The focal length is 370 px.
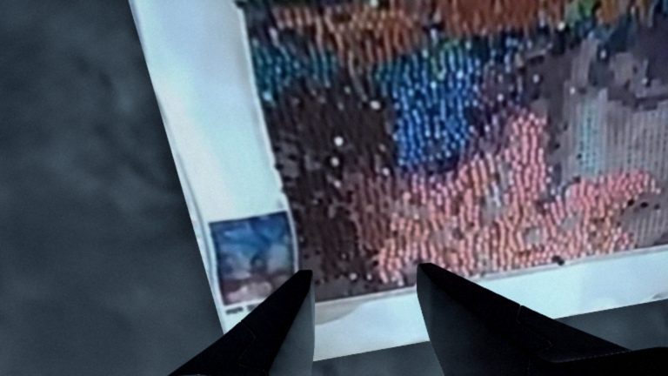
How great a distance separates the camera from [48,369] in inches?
6.41

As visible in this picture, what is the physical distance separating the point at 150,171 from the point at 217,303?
0.183ft

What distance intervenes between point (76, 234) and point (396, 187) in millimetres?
126

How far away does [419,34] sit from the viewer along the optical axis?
12.0 centimetres

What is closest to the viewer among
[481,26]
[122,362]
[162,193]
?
[481,26]

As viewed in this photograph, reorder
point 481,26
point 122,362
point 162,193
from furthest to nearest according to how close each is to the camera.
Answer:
point 122,362, point 162,193, point 481,26

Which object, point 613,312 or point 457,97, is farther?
point 613,312

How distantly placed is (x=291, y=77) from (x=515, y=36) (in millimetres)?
75

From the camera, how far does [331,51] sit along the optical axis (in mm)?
120

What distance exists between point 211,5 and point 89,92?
0.055 meters

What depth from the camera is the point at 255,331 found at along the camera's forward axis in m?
0.069

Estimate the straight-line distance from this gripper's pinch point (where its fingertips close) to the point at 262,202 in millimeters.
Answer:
48

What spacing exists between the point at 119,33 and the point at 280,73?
0.056 meters

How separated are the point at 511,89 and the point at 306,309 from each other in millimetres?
100

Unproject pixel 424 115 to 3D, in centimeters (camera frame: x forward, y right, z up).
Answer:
(12.7, 3.1, 2.5)

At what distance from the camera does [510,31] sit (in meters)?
0.121

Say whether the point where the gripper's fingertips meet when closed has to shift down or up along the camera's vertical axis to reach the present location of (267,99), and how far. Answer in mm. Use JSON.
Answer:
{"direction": "up", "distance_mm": 57}

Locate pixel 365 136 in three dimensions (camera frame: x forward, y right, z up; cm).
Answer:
(12.8, 1.1, 1.8)

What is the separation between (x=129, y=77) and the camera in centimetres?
12.7

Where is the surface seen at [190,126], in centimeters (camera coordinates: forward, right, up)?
(12.3, -4.8, 2.0)

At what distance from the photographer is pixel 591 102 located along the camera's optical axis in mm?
129

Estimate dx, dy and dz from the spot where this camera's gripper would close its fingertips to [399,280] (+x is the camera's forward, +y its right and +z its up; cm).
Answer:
(3.5, 1.6, -0.8)

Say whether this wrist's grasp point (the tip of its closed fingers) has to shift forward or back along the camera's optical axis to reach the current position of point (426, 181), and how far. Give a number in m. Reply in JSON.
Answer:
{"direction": "forward", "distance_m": 0.025}

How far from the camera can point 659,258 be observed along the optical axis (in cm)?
14.8

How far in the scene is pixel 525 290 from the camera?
149mm

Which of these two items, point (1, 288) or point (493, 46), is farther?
point (1, 288)

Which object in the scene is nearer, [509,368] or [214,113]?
[509,368]
